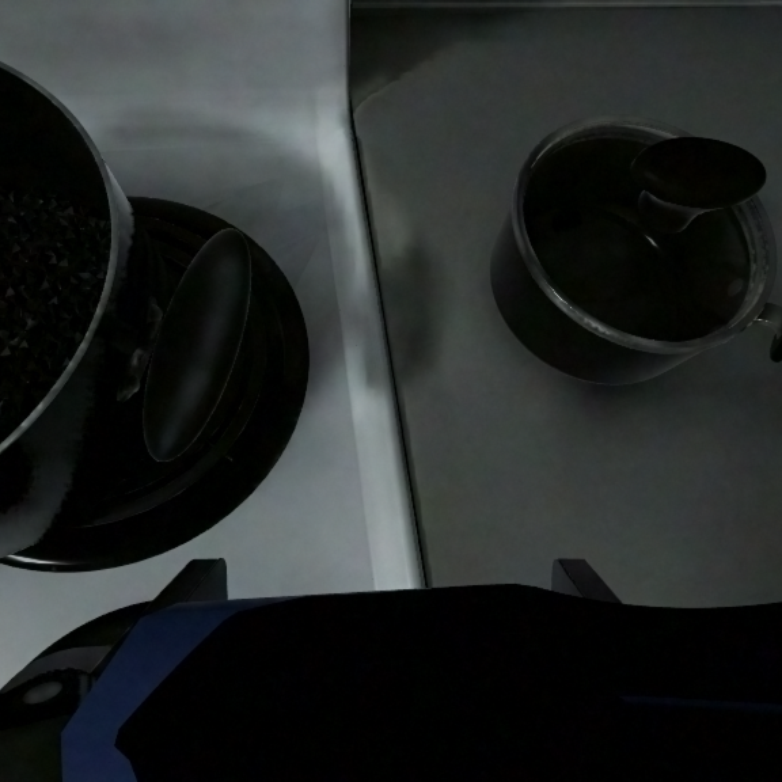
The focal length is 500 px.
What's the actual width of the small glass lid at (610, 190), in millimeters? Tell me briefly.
150 mm or so.
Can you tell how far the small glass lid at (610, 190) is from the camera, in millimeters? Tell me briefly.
Depth: 266 mm.
